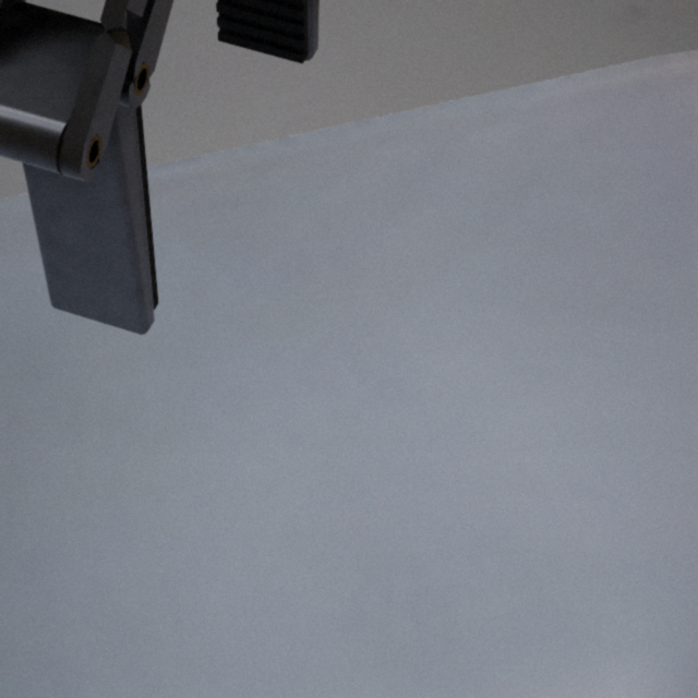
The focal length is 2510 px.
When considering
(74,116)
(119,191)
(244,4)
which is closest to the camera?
(74,116)

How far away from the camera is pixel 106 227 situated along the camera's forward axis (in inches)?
18.66

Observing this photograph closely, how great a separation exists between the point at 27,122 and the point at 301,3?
0.12m

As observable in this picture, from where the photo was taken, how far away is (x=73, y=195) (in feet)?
1.54

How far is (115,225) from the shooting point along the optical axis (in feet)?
1.55

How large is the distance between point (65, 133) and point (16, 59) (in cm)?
2.1

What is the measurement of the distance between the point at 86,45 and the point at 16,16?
0.049 ft

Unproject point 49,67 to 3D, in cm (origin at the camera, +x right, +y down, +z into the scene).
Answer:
(-5.2, -4.9, 43.5)

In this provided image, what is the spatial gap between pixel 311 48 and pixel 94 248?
0.09 meters

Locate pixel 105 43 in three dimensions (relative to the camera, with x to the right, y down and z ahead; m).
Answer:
(-0.041, -0.052, 0.425)

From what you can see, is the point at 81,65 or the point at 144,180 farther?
the point at 144,180

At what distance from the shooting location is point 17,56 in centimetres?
43.7

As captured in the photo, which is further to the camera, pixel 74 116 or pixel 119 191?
pixel 119 191

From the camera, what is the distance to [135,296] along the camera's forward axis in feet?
1.60

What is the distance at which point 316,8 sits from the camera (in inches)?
21.34

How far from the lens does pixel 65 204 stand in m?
0.47

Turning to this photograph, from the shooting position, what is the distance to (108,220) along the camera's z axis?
47.2 centimetres

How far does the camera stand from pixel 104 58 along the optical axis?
425 millimetres

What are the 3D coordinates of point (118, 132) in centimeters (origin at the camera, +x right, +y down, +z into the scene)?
(-4.1, -3.9, 45.1)

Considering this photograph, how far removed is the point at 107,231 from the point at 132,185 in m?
0.01

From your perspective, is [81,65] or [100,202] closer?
[81,65]

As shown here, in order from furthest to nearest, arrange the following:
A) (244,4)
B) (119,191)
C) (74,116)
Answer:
(244,4), (119,191), (74,116)
